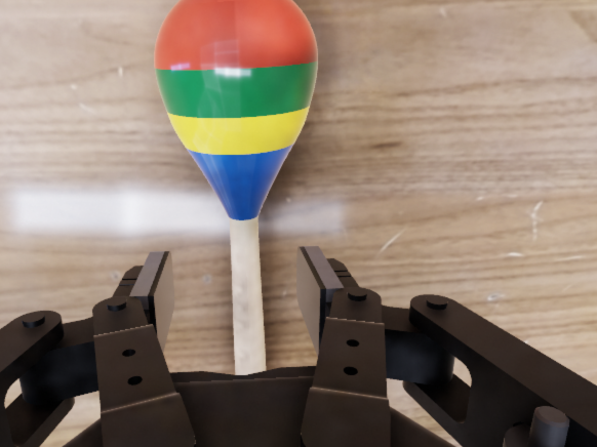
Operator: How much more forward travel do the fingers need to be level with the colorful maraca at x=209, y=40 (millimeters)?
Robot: 12
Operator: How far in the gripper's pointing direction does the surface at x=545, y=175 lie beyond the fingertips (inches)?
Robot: 2.7
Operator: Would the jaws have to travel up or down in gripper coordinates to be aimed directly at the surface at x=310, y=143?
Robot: up
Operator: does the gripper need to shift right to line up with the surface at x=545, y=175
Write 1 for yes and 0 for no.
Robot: 1
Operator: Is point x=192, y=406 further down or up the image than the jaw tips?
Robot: down
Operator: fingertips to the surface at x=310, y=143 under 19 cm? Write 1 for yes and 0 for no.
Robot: 1
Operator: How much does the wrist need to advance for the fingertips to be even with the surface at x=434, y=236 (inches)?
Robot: 2.6
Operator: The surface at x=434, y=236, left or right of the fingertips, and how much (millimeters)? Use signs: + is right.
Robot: +101
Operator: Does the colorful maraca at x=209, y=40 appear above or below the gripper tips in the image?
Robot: above
